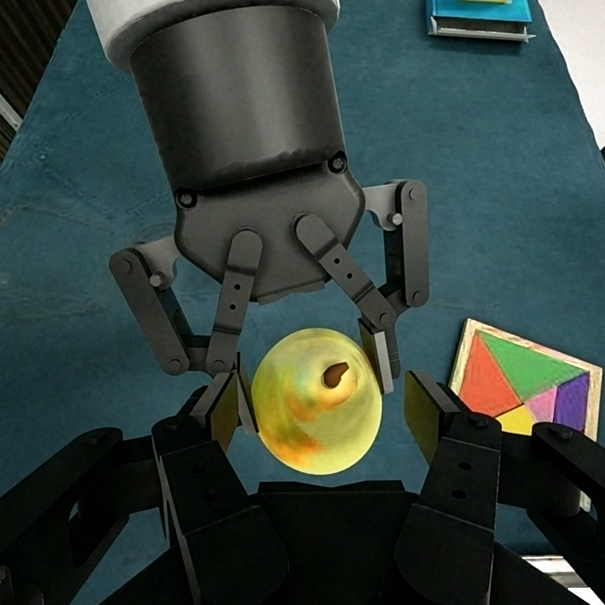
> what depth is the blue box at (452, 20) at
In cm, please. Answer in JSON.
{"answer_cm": 51.7}
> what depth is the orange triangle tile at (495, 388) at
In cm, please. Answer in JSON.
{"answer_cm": 31.0}
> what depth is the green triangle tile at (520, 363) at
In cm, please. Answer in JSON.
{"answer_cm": 31.8}
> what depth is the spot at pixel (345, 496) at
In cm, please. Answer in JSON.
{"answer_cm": 7.4}
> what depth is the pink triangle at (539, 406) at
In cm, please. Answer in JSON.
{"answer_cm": 30.4}
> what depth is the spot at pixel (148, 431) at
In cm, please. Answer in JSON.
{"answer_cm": 31.1}
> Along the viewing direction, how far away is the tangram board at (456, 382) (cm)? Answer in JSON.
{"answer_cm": 31.3}
